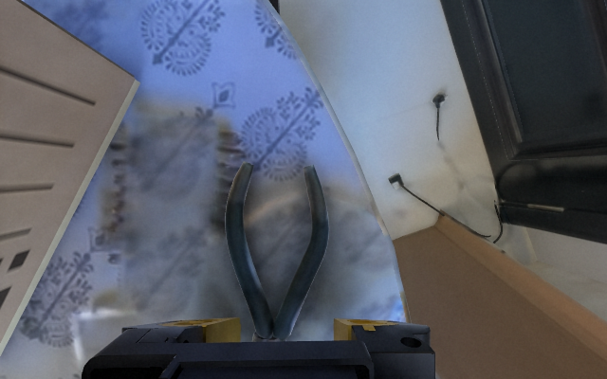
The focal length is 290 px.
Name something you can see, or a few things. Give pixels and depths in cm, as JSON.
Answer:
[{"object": "power cord", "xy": [397, 182], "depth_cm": 82.3}, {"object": "needle nose pliers", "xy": [235, 230], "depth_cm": 14.4}]

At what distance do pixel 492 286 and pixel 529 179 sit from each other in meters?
0.311

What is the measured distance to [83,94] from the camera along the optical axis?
0.113 m

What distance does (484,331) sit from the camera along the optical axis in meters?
0.551

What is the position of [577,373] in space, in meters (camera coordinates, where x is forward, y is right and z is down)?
(0.453, 0.429, 0.289)

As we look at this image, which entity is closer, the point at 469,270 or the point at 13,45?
the point at 13,45

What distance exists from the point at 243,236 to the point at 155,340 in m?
0.072

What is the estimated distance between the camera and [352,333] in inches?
3.71

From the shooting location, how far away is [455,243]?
0.766 m

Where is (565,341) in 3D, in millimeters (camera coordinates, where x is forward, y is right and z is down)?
(496, 450, 261)

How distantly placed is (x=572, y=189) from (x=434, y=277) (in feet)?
1.162

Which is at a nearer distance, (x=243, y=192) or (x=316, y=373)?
(x=316, y=373)

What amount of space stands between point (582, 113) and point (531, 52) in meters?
0.166

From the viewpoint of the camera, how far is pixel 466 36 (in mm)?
775

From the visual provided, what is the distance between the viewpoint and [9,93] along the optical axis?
0.086 meters

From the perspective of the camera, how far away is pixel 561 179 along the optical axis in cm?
65.9

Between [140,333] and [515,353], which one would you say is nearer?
[140,333]

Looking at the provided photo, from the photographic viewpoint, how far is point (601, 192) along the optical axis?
58.2 centimetres
